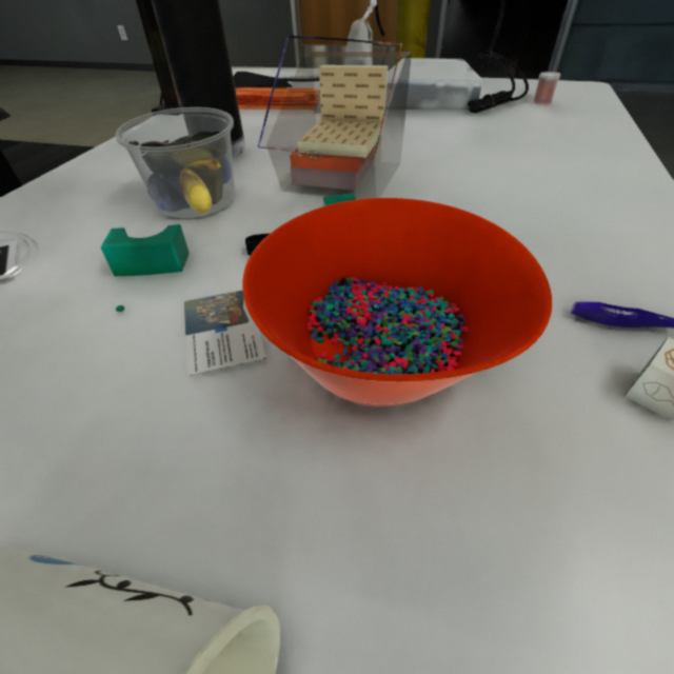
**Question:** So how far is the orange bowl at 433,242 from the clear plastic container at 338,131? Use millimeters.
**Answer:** About 169 mm.

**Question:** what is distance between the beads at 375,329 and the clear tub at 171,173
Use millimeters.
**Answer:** About 263 mm.

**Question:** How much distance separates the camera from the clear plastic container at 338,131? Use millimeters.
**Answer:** About 381 mm.

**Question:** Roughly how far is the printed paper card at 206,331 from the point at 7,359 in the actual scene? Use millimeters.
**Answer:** About 142 mm.

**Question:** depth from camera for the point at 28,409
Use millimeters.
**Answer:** About 254 mm.

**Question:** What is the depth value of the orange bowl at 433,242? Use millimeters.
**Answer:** About 295 mm.

